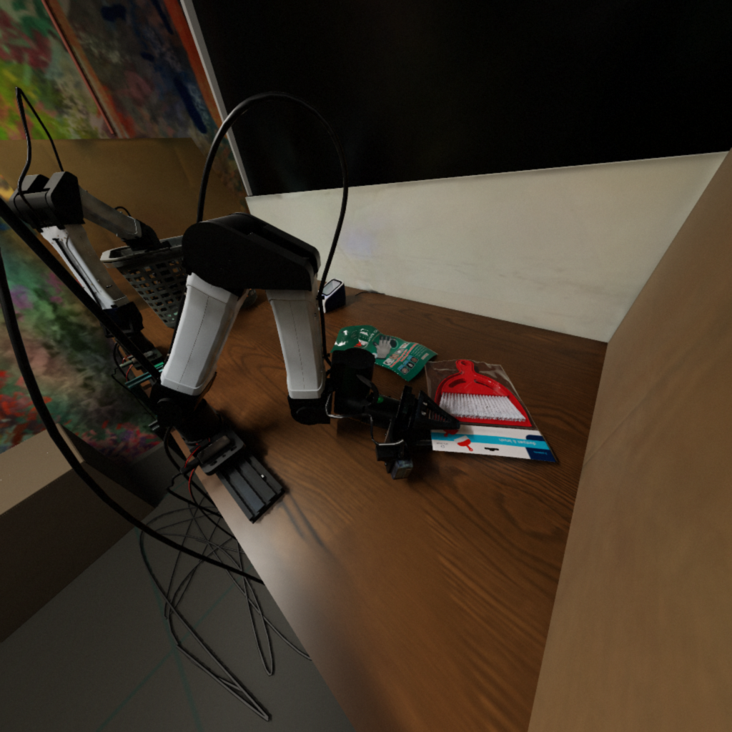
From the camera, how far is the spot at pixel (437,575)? 30.1 centimetres
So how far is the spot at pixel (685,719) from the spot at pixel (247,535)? 41.4 centimetres
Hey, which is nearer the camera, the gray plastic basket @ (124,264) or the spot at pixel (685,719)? the spot at pixel (685,719)
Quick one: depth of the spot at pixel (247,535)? 35.8 centimetres
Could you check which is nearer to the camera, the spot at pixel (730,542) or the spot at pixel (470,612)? the spot at pixel (730,542)
